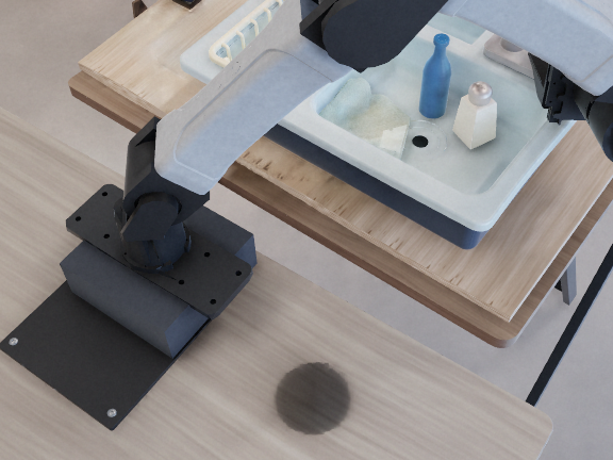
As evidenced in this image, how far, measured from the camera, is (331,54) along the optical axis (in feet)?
2.053

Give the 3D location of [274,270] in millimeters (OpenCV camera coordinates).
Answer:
(-35, 44, 929)

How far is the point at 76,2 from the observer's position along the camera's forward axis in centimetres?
225.5

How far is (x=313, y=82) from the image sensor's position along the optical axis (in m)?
0.671

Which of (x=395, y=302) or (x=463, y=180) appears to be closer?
(x=463, y=180)

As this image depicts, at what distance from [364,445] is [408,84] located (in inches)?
17.07

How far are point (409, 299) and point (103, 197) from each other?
0.899 m

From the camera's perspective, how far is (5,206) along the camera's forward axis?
39.03 inches

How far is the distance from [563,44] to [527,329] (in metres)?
1.066

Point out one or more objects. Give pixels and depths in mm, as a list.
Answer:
- blue bottle [440,64]: 922 mm
- yellow dish rack [251,16]: 1001 mm
- white salt shaker [483,117]: 923 mm

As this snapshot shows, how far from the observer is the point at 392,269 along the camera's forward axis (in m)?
0.909

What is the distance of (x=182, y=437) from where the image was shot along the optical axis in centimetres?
81.9

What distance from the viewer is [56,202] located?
0.993 m

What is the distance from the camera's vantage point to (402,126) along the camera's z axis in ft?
3.189

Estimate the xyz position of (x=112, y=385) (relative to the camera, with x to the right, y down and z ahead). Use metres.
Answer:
(-0.191, 0.153, 0.846)

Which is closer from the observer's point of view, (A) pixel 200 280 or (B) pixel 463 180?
(A) pixel 200 280

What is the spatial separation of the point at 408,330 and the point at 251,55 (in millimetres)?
1055

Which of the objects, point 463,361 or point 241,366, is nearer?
point 241,366
